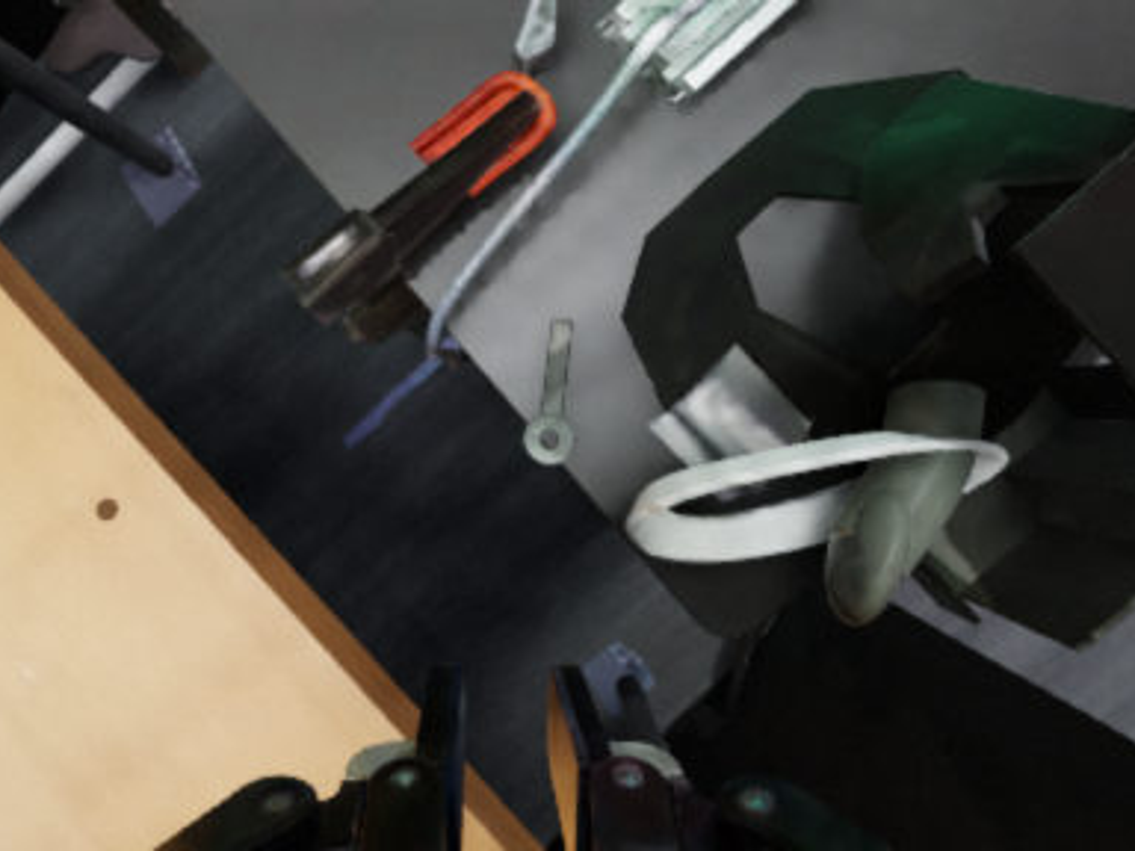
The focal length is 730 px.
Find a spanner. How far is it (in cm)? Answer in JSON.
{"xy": [545, 456], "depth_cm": 27.1}
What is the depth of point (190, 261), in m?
1.139
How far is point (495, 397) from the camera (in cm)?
111.7
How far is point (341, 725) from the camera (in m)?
0.265
